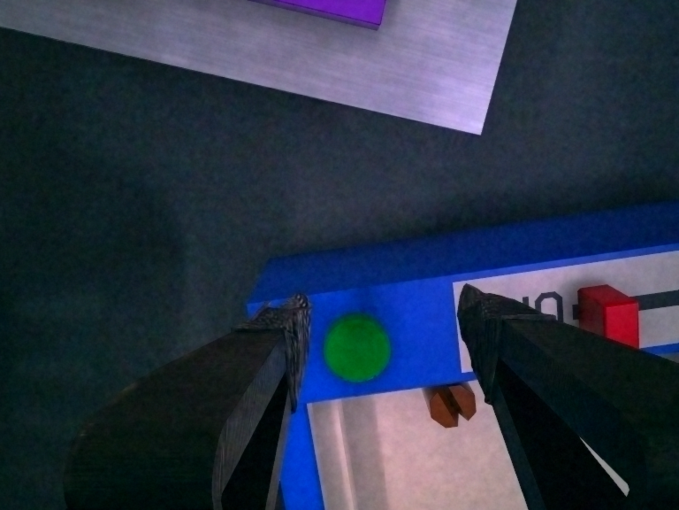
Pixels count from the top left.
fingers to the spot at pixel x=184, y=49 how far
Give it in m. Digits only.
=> 0.092
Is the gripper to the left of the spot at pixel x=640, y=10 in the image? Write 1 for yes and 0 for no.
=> 1
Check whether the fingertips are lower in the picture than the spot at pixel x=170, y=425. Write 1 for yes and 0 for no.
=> 0
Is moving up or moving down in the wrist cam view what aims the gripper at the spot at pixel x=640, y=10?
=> up
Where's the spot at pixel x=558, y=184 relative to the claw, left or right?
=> right
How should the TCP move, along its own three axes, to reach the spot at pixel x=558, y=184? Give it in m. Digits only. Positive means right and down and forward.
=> [0.094, 0.019, 0.123]
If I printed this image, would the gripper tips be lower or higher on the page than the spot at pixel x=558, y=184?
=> lower
